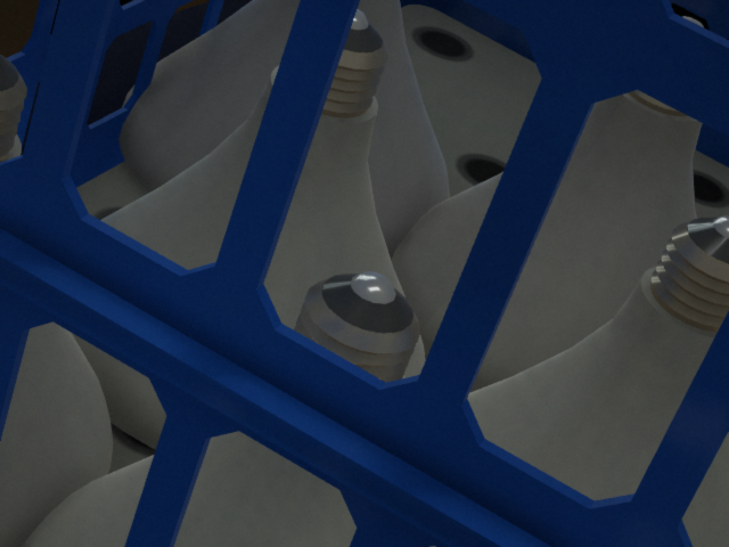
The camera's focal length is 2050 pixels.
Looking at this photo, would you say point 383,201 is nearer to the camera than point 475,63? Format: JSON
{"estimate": true}
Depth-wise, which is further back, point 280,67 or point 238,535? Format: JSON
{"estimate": "point 238,535"}
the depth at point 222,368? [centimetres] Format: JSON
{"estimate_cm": 25.7}
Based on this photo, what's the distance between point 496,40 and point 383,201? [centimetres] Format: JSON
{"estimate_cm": 20.7}
